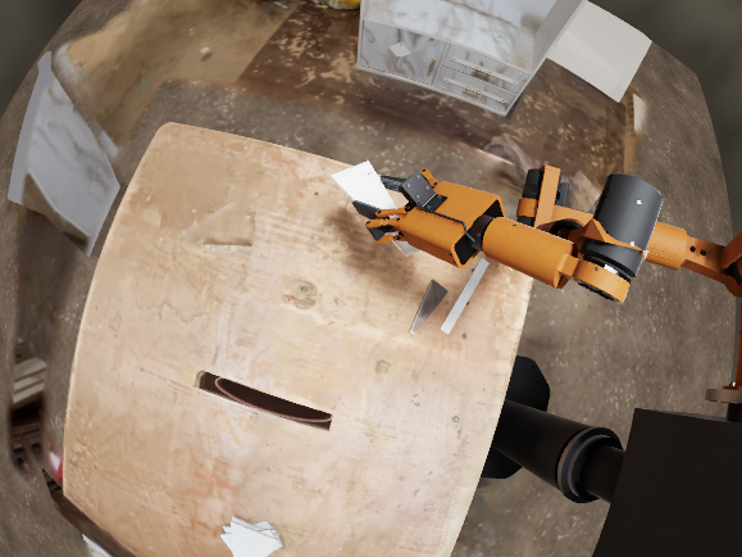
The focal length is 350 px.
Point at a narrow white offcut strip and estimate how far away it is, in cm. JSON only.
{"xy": [468, 290], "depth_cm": 75.6}
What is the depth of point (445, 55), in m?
1.459
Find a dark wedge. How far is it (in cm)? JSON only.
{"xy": [433, 300], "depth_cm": 73.2}
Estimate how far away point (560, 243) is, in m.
0.274
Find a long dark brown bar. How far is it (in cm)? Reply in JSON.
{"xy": [63, 502], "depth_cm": 53.6}
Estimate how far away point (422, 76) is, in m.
1.654
